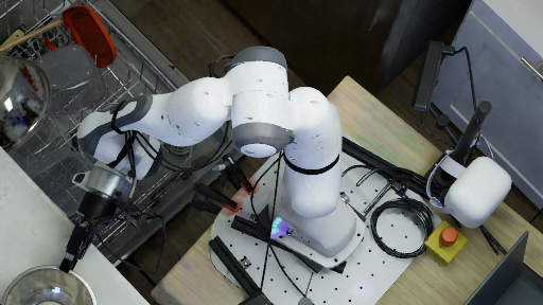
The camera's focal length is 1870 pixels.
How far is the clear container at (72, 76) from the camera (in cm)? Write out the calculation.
Physical span ≈ 12.9 cm
Edge pixels: (50, 85), (100, 72)
Apparent span = sqrt((100 - 50)^2 + (85 - 72)^2) = 52 px
Distance from the camera = focal length * physical span / apparent span = 1870 * 12.9 / 52 = 463.9 cm
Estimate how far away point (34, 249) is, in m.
4.00
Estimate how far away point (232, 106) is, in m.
3.58
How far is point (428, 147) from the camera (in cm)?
432.0
